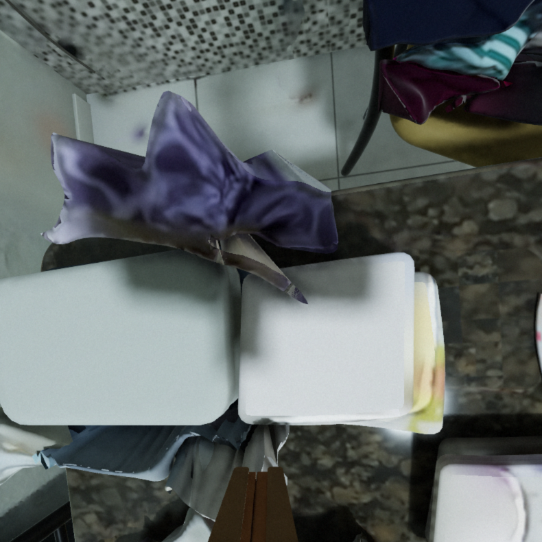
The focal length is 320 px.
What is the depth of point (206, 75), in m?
1.057
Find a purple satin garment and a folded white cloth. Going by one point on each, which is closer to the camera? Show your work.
Purple satin garment: at (139, 198), depth ~ 15.7 cm
Folded white cloth: at (537, 528), depth ~ 20.4 cm
Depths: 15.7 < 20.4
Closer: purple satin garment
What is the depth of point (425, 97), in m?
0.397
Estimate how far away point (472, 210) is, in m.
0.241
